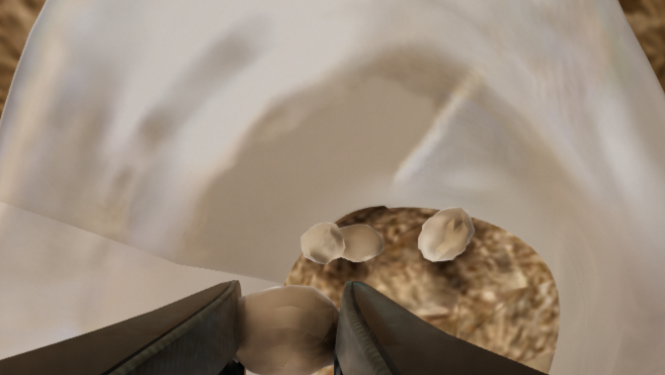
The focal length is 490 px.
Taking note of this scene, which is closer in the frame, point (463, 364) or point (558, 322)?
point (463, 364)

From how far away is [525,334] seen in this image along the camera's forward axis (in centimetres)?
18.8

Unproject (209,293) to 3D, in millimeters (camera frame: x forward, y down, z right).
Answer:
(72, 16, -18)

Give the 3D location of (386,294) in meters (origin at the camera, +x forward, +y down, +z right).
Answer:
(0.178, 0.039, 0.020)

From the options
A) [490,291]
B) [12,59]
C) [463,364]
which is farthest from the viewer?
[490,291]

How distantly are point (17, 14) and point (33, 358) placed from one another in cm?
11.5

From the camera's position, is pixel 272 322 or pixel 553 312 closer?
pixel 272 322

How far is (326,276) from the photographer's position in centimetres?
18.4

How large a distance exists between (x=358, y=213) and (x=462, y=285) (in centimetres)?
4.7

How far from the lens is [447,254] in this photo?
0.548 ft

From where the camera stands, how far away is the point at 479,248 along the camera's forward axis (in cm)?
18.4

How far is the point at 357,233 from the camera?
0.564 feet

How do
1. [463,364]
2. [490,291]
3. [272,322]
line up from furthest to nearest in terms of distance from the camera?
[490,291], [272,322], [463,364]

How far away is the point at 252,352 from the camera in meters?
0.07

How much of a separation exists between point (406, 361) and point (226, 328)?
0.03 meters

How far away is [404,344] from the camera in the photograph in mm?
46

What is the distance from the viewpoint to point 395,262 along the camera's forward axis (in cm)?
18.1

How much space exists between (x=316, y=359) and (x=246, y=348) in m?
0.01

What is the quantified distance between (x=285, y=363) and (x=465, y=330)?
0.422 ft

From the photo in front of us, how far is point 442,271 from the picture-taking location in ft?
0.59

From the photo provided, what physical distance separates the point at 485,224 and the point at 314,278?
6.8cm

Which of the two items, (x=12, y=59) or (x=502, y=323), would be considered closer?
(x=12, y=59)

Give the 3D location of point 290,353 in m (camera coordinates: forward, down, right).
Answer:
(0.073, 0.025, -0.006)
